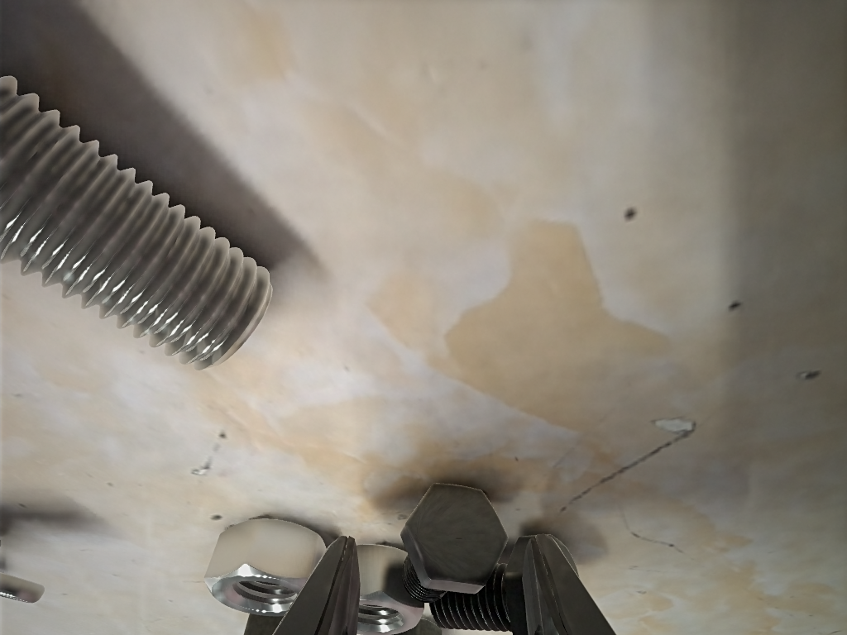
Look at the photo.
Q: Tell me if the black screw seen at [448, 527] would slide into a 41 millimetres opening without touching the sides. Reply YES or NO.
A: YES
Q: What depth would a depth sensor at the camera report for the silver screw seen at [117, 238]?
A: 47 millimetres
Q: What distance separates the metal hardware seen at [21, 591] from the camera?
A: 98 millimetres
